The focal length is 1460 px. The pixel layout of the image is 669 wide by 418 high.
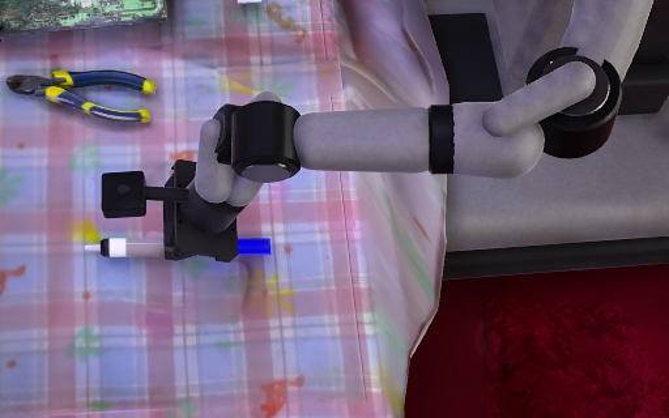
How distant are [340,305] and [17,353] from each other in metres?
0.34

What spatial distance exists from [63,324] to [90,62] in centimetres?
32.3

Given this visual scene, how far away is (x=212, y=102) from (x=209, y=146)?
0.908 ft

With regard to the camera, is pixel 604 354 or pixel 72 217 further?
pixel 604 354

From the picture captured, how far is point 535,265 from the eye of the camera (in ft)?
6.61

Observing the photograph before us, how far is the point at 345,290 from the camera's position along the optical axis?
5.126ft

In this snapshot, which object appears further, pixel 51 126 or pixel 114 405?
pixel 51 126

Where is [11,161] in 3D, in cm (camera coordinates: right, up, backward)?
(-35.2, 5.2, -159.4)

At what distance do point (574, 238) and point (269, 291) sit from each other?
569 millimetres

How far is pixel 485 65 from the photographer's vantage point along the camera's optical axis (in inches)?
79.39

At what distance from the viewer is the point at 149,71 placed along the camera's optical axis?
1.67 m

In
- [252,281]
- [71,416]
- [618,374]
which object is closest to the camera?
[71,416]

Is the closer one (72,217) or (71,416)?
(71,416)

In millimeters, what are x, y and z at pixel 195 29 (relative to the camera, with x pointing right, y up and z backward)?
(-162, 209, -1700)

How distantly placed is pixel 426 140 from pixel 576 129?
0.14 metres

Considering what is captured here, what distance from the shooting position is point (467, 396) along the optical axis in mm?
2005

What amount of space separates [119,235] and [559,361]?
0.75 m

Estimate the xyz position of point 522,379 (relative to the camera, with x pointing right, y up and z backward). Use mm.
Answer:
(260, -236, -2026)

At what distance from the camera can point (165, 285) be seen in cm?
154.7

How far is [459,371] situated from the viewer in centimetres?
202.1

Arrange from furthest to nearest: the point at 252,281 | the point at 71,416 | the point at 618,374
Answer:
the point at 618,374 → the point at 252,281 → the point at 71,416

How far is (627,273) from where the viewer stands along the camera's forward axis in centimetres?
212.3

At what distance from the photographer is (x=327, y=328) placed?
5.054ft
